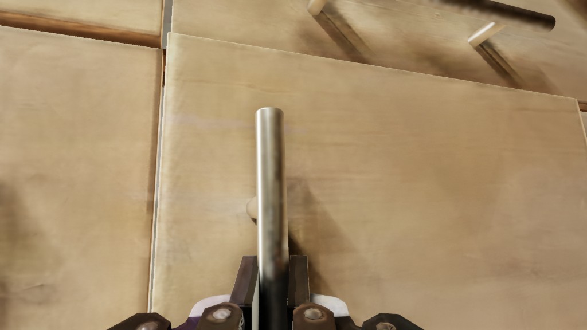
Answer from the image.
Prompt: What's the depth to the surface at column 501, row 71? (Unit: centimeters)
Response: 26.5 cm.

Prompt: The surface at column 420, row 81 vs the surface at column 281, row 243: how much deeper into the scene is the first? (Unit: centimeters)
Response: 8.9 cm.

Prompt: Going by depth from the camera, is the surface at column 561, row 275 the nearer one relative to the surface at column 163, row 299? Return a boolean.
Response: False

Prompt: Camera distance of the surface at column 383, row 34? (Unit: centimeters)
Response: 23.5 cm.

